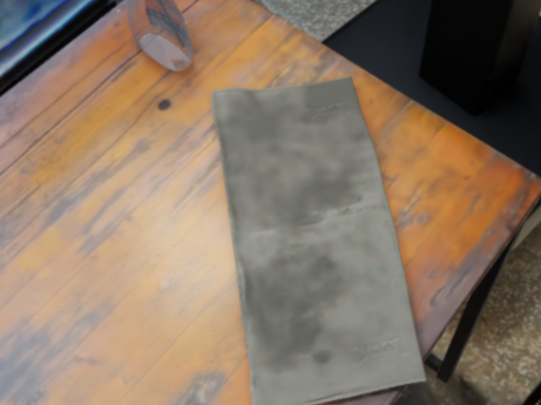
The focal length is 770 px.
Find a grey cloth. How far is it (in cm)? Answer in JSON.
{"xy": [349, 268], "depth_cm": 86.6}
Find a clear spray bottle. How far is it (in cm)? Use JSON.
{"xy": [156, 17], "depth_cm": 92.1}
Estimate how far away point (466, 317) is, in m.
1.272
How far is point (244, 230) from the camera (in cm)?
88.3
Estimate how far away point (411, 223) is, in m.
0.906
